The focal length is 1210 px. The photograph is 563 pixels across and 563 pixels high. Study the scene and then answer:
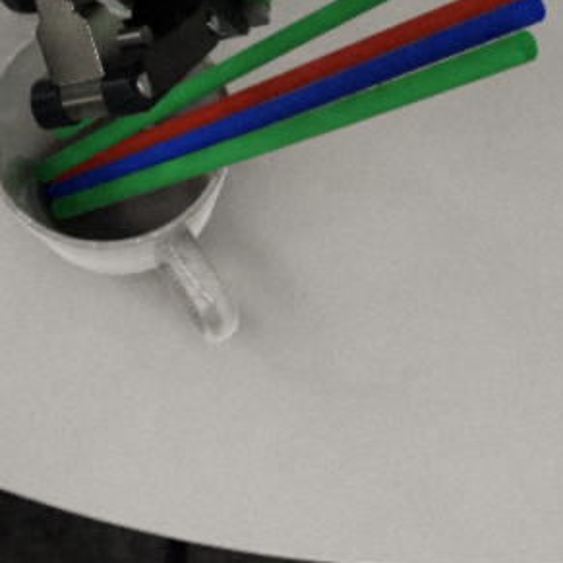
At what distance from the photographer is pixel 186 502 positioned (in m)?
0.51

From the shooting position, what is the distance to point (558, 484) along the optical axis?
1.695 ft

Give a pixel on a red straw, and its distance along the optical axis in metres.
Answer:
[372, 49], 0.373 metres

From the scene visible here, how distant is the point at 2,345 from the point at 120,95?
275 mm

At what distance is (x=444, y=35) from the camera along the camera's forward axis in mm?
350

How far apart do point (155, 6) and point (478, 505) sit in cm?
28.6

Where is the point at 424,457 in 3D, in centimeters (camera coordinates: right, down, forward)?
(5.9, 7.3, 51.6)

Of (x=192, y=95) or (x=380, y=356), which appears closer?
(x=192, y=95)

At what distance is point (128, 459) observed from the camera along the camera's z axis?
50.8 cm

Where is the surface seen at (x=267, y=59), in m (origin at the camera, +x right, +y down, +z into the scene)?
(-0.005, -0.077, 0.416)

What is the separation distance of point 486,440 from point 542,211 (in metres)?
0.10

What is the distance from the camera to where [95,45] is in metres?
0.26

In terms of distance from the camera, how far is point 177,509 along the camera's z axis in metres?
0.51

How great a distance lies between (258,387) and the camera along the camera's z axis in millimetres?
517

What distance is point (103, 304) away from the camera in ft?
1.71

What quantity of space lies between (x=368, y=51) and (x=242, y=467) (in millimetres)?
206
